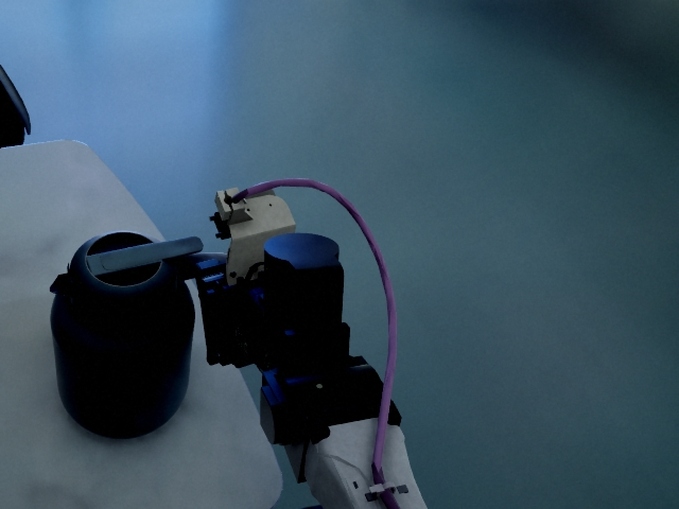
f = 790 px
how far is the point at (492, 318) from the point at (137, 475) in real life
[feet] Just the number.
Answer: 4.7
Depth estimate for the point at (492, 318), please. [feet] Just the number.
Answer: 6.9
In this picture, how far from the camera is the point at (137, 475), in feet? Just the number.
Answer: 2.7
does the point at (469, 251) sit further than 10 feet away from the lens
Yes or no?
Answer: No
Tell me the distance from the viewpoint to the point at (253, 368). [feet] Just the number.
Answer: 6.0
Which one is closer to the lens, the point at (369, 278) or the point at (222, 330), in this image?
Answer: point at (222, 330)
Report the point-to-point distance between the point at (369, 278) and the point at (469, 251). [feet] Just the number.
Answer: 1.1
